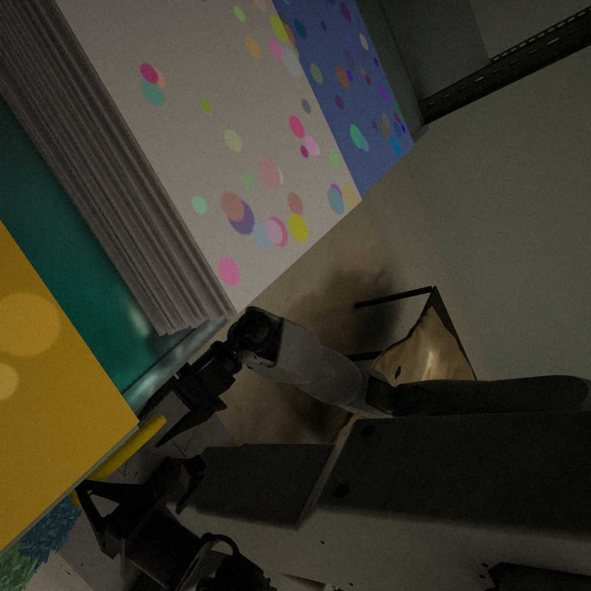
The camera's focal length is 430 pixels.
What is the distance between the camera and the surface at [473, 475], in cm? -> 55.2 cm
Work out how far the surface at [127, 484] is from the camera's viewpoint. Report lengths in cm. -> 51.2 cm
Compared with the surface at [464, 519], is the surface at [46, 490] farther from the camera? Answer yes or no. -> no
What's the camera's distance to the surface at [399, 460], in cm? -> 63.5 cm
What distance separates the surface at [433, 427] from the camera, in cm? -> 65.7 cm
How far from the camera would you say the surface at [244, 175] is, in cm? -> 35.7 cm
how far apart the surface at [244, 175] and the surface at [464, 519]
Report lengths in cm. -> 45.9 cm
